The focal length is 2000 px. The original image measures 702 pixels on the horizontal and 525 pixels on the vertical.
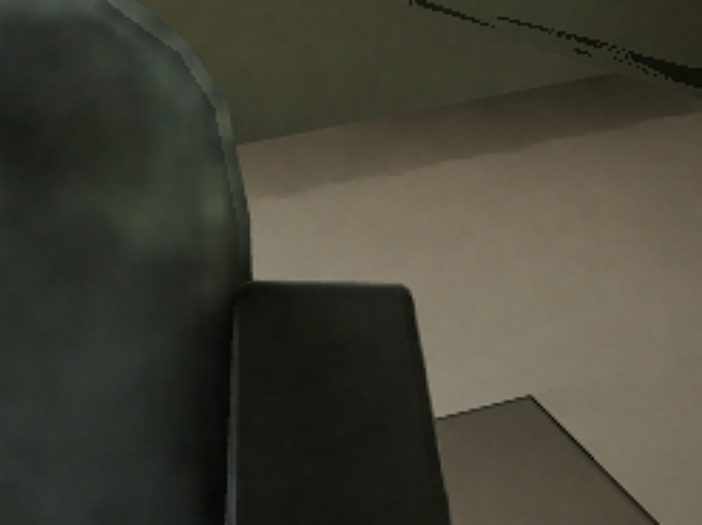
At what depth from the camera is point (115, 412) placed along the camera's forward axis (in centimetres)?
7.6

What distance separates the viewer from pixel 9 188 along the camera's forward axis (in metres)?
0.07

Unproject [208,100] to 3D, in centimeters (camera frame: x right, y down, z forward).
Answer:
(-0.5, -0.6, 7.2)

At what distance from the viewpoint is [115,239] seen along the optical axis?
7.4cm

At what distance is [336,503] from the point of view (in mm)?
60

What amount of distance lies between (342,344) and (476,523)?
5.480 feet

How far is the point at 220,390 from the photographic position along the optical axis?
76 millimetres

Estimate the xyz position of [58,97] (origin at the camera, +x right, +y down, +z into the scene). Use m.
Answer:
(-0.011, -0.006, 0.072)

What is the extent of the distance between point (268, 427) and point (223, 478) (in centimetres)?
1.4

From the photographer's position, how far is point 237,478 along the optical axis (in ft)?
0.20

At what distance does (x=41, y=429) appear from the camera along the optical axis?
0.08 meters

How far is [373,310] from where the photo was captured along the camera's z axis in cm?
7.3

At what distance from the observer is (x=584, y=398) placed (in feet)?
6.22

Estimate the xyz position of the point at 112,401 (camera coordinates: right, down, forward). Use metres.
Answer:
(-0.009, 0.005, 0.076)

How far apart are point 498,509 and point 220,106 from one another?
5.538 feet
